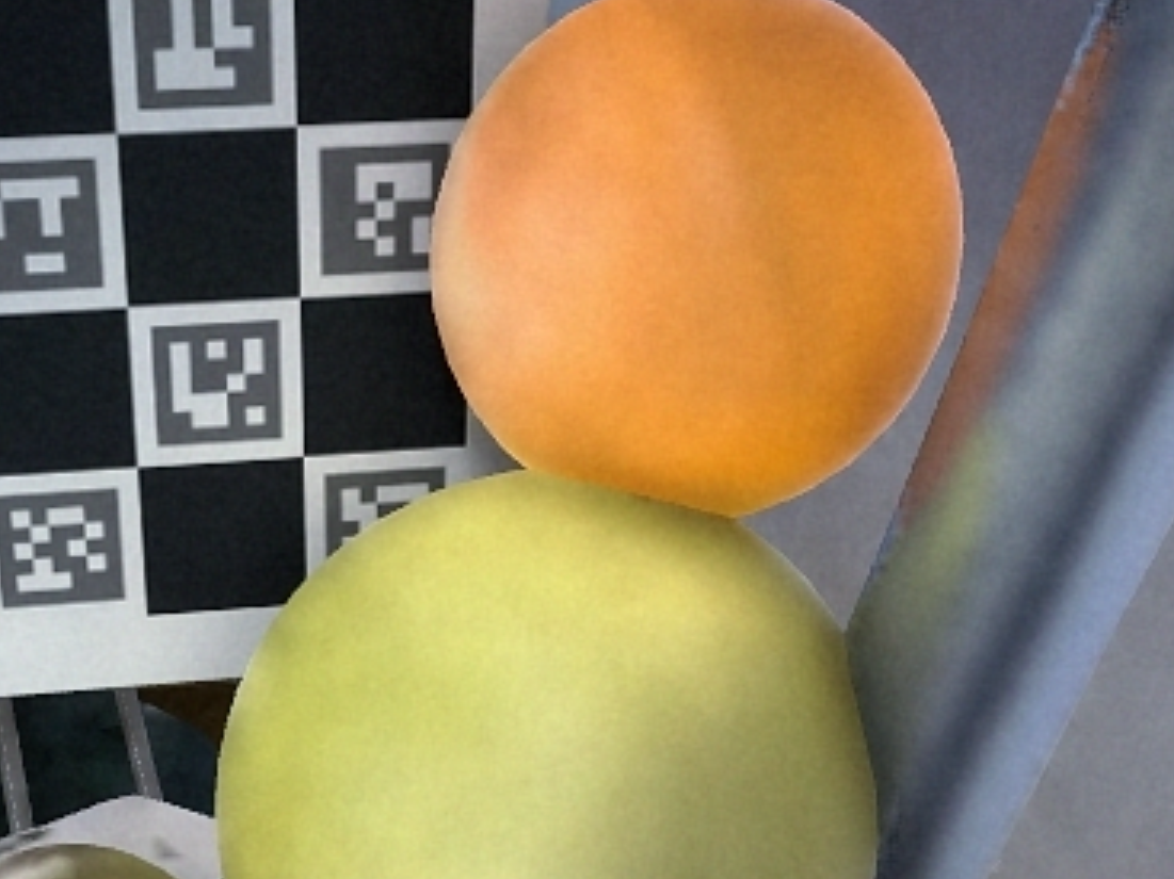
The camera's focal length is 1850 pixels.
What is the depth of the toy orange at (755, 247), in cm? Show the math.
True size ≈ 5.6 cm
Opposite edges: (444, 174), (956, 295)
Size in pixels = √((956 - 444)² + (295 - 174)²) = 526 px
Distance = focal length · true size / size in pixels = 1850 · 5.6 / 526 = 19.7 cm
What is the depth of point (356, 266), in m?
0.218
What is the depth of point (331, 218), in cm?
21.5
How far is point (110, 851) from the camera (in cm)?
22.4
